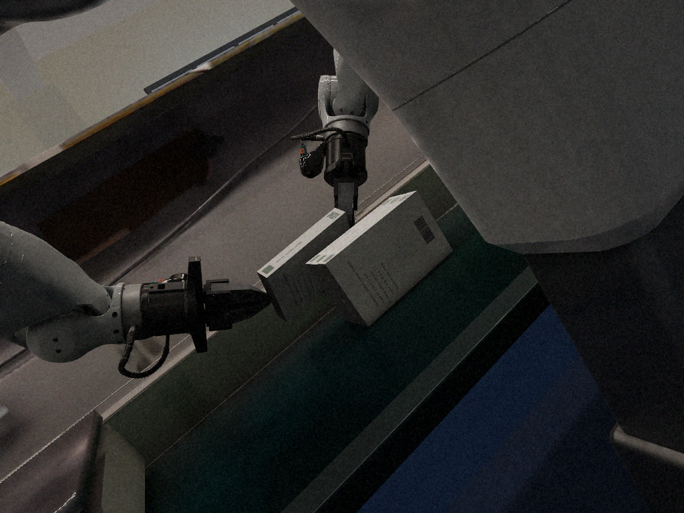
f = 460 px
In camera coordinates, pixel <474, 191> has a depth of 0.31 m.
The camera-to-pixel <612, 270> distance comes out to 0.30 m.
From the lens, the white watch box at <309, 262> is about 0.61 m away.
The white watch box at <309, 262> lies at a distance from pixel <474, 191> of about 0.33 m.
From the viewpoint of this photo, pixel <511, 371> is 1.54 m away.
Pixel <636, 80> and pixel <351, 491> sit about 0.33 m from each other.
